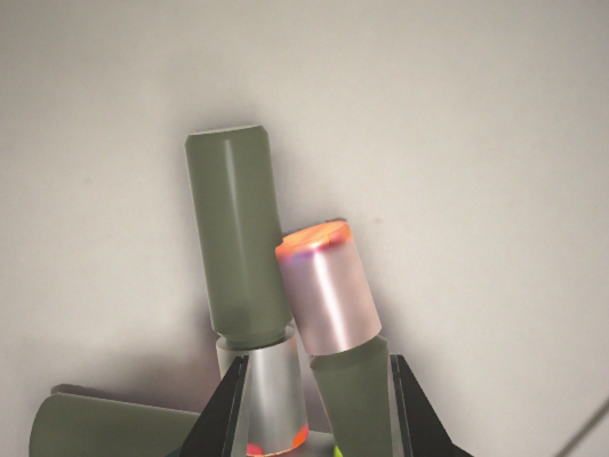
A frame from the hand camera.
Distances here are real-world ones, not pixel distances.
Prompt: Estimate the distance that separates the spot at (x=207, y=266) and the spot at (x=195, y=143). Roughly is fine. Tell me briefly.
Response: The distance is about 3 centimetres.

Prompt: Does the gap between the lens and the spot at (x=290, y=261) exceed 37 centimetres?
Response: no

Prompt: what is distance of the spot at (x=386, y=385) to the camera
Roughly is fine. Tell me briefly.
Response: It's roughly 19 centimetres from the lens.

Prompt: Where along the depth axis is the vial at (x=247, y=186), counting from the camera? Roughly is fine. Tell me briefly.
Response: Around 18 centimetres.

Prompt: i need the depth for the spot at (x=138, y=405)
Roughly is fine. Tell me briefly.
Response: Depth: 20 centimetres.

